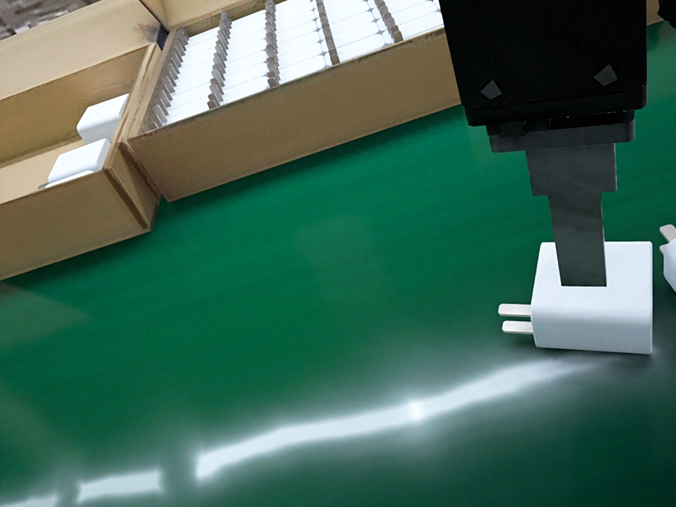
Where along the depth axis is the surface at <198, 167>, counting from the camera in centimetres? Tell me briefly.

The depth at the surface at <198, 167> is 50.4 centimeters.

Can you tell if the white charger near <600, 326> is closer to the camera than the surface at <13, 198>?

Yes.

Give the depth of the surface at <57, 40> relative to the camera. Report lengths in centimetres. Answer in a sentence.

Relative to the camera, the surface at <57, 40> sits at a depth of 79.8 centimeters.

